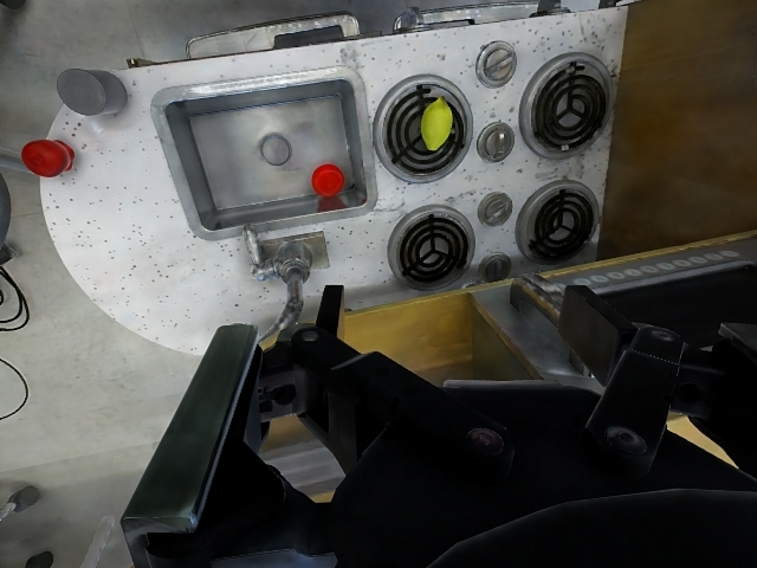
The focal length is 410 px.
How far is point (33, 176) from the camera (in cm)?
97.1
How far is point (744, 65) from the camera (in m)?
0.405
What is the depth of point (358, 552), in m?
0.063
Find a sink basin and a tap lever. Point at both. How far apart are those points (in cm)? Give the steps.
Sink basin: pixel (270, 118), depth: about 56.4 cm
Tap lever: pixel (252, 245), depth: about 52.9 cm
Difference in the image plane: about 17.7 cm
Depth difference = 56.4 - 52.9 = 3.5 cm
Distance = sqrt(difference in the image plane^2 + depth difference^2) = sqrt(17.7^2 + 3.5^2) = 18.0 cm
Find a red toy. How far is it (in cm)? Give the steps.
Location: (46, 163)
Edge pixels: (47, 139), (47, 177)
Size in the image = 177 - 139 = 38 px
True size: about 3.9 cm
Depth = focal length * true size / size in the image = 410 * 3.9 / 38 = 42.1 cm
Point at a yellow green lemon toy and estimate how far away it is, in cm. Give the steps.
Location: (440, 120)
Edge pixels: (437, 99), (437, 148)
Size in the image = 148 - 99 = 49 px
True size: about 5.7 cm
Depth = focal length * true size / size in the image = 410 * 5.7 / 49 = 47.7 cm
